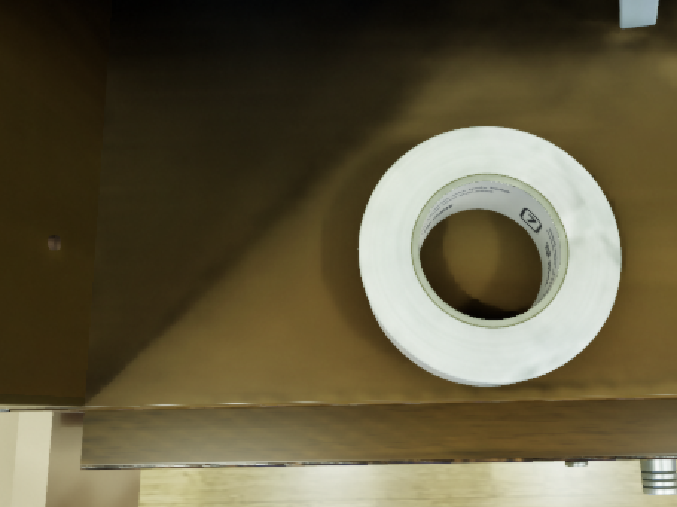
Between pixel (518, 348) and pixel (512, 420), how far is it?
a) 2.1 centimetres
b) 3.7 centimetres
b)
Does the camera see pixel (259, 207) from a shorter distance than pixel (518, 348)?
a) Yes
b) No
b)
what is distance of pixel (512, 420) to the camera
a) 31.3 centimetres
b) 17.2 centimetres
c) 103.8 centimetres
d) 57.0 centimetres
b)
